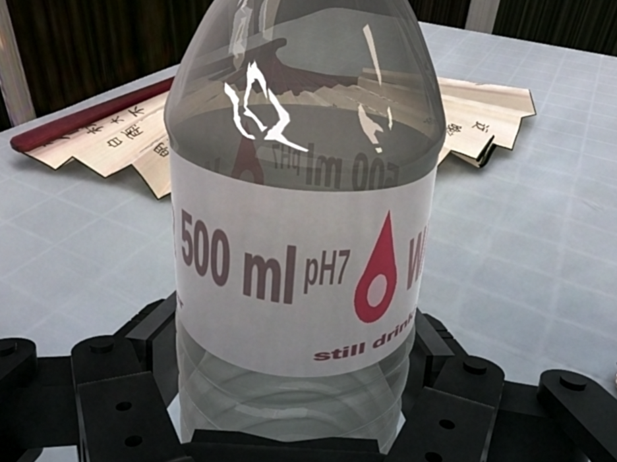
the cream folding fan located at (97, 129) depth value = 17.1 in
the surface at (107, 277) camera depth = 12.1 in
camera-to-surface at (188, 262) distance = 4.2 in
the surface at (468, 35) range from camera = 31.6 in
